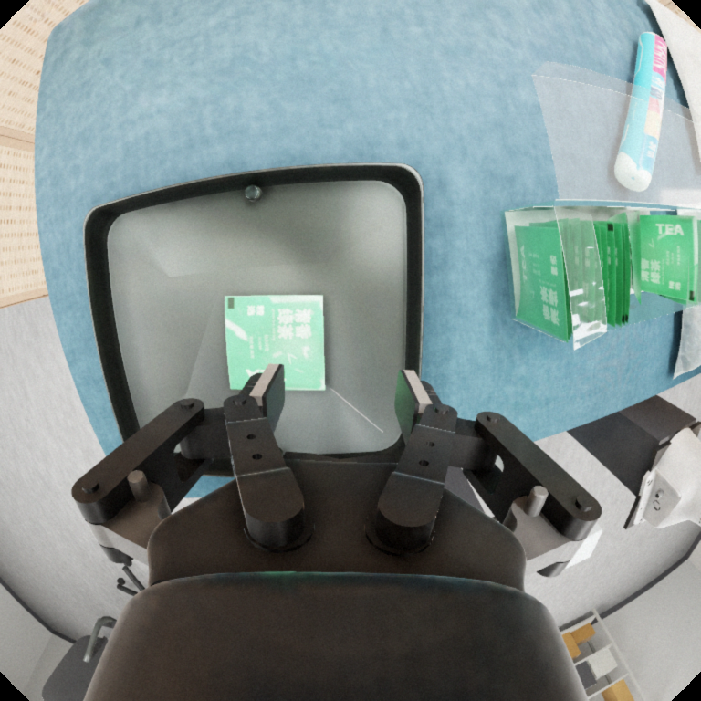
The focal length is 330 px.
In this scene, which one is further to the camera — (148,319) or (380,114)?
(148,319)

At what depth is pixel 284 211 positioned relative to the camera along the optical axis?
253mm

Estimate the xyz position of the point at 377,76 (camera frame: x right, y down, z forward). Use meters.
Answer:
(0.024, -0.248, 0.223)

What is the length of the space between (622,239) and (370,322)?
0.235 metres

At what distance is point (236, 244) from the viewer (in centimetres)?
26.1

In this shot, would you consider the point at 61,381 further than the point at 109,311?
Yes

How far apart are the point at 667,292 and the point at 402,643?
1.352ft

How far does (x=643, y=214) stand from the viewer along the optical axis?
0.858ft

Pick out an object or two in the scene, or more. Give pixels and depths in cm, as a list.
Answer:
- green sachet [257,328]: 27.9 cm

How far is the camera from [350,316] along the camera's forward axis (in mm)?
284

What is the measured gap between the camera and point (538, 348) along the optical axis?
305 millimetres

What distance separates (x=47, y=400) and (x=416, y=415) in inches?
68.24

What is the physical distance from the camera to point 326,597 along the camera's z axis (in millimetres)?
24

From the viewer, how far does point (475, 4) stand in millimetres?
190

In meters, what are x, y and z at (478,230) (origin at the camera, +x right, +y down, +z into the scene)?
(0.117, -0.109, 0.269)

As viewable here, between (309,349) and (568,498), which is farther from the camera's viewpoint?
(309,349)

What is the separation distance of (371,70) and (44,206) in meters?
0.382

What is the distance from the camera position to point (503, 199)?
0.261 metres
